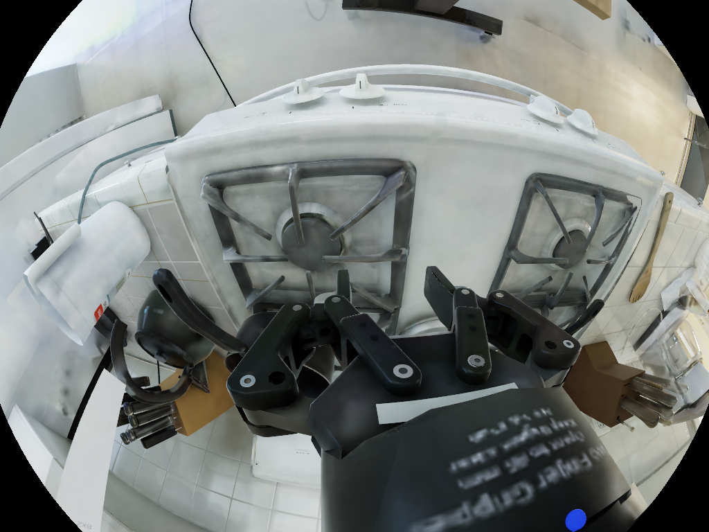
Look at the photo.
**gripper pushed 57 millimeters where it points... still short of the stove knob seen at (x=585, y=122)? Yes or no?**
yes

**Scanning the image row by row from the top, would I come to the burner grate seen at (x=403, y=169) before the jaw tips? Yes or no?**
yes

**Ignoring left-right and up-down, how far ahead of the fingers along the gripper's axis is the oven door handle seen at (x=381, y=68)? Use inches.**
9.1 inches

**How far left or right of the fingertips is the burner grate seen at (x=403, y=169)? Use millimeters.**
38 millimeters to the right

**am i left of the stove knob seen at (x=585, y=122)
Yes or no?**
yes

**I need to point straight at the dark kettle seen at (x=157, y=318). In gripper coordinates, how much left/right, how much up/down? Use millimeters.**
362 millimeters to the left; 150 millimeters down

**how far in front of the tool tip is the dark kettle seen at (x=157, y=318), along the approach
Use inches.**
6.6 inches

